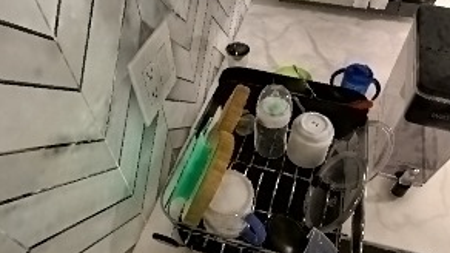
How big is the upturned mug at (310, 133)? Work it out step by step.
True span ≈ 11.0 cm
Edge pixels: (300, 166), (318, 112)
Apparent span = sqrt((318 - 300)^2 + (166 - 112)^2) = 57 px
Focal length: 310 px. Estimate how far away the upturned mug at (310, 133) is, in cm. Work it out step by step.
Distance = focal length * true span / apparent span = 310 * 11.0 / 57 = 59.8 cm
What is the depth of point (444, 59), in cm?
53.4
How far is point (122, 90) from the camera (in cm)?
42.5
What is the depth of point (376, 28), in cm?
108.2
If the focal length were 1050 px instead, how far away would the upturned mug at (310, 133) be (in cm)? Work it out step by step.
Distance = focal length * true span / apparent span = 1050 * 11.0 / 57 = 202.6 cm
